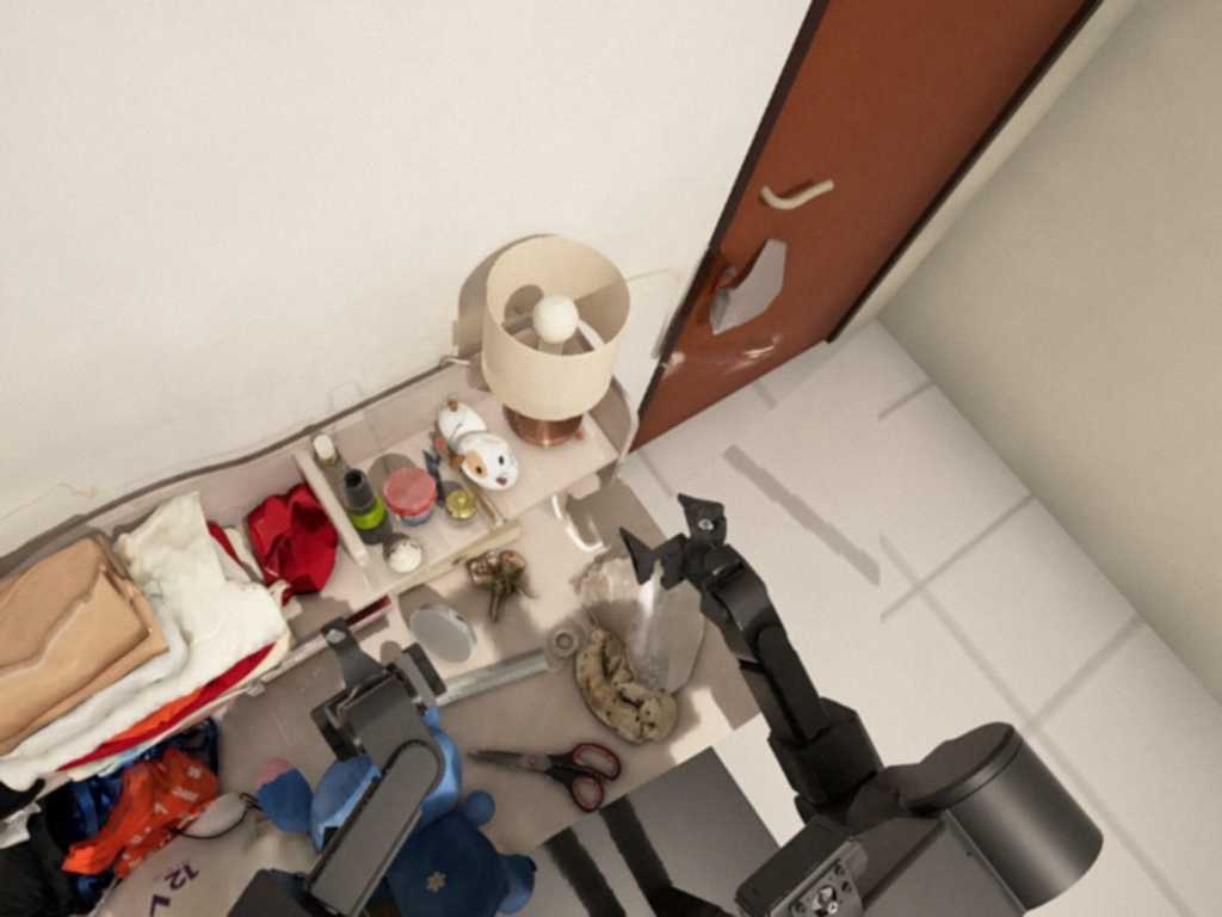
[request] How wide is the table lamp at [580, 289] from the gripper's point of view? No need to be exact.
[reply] Looks like 16 cm.
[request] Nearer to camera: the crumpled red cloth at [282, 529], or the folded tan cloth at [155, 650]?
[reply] The folded tan cloth, I think.
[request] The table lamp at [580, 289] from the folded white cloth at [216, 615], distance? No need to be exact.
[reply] The distance is about 57 cm.
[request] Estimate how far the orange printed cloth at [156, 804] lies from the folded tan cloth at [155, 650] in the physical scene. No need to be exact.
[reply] About 30 cm, straight-line.
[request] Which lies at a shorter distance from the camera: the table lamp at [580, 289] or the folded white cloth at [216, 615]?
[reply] I'd say the folded white cloth.
